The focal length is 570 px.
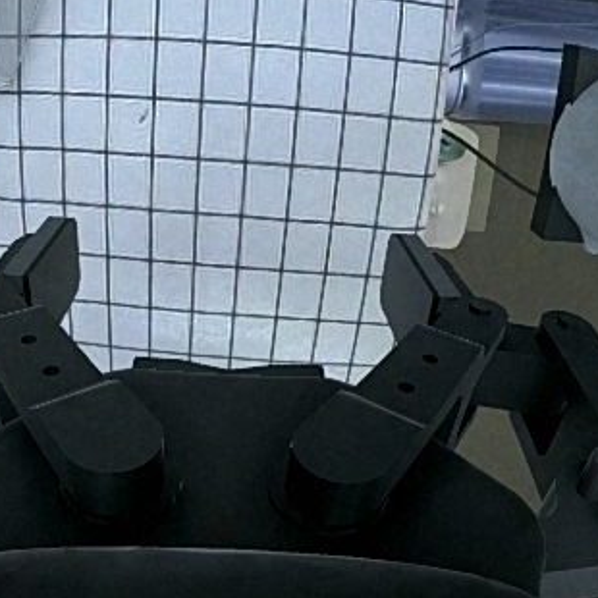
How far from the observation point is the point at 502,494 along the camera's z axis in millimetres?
70

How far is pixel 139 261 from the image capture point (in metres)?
0.48

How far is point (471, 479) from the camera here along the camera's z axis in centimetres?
7.3

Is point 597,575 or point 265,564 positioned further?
point 597,575

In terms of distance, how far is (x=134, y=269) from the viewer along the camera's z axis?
1.595 feet

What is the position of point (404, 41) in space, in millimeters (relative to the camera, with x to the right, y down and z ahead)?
(88, -199, 414)

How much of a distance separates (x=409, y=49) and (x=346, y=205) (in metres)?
0.14

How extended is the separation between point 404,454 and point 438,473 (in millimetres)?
11

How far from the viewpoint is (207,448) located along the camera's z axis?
74 mm

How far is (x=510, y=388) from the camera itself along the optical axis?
112 millimetres

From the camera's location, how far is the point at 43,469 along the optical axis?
0.07 m

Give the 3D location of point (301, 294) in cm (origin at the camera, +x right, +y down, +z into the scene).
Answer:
(0.3, -0.4, 51.0)

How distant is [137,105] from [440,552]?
42.6 centimetres

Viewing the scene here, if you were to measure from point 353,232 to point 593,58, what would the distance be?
0.841 ft

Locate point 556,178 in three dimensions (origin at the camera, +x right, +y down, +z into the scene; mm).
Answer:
(223, -94, 450)

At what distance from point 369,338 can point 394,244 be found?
1.307 ft

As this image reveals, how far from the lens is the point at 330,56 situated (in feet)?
1.36

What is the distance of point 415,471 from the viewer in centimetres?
7.4

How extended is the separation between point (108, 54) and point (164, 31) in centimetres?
4.9

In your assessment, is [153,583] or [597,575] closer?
[153,583]
